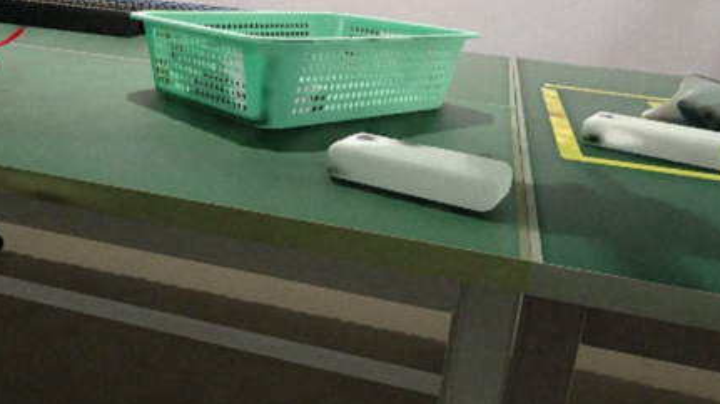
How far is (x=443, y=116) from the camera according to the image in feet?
3.25

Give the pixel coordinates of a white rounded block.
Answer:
(431, 171)

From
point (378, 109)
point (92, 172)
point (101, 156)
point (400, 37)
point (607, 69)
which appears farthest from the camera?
point (607, 69)

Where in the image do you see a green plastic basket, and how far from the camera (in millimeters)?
(273, 82), 787 millimeters

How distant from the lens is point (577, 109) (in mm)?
1140

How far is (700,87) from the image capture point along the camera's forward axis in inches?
38.42

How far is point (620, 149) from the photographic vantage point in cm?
90.0

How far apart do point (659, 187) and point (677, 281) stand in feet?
0.81

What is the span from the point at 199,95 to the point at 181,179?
0.28 meters

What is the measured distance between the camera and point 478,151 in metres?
0.83

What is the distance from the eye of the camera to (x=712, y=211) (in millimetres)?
711

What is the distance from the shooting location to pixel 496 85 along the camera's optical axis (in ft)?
4.20

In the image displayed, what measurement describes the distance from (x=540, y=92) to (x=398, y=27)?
293 millimetres

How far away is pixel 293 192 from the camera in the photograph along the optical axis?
0.62 metres

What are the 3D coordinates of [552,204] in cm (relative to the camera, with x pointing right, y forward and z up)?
(16.3, 67.4, 0.0)

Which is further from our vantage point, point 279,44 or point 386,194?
point 279,44

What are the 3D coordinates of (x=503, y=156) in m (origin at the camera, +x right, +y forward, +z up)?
(0.151, 0.820, 0.051)

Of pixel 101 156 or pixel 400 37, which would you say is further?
pixel 400 37

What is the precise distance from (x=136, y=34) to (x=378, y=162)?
3.179 feet
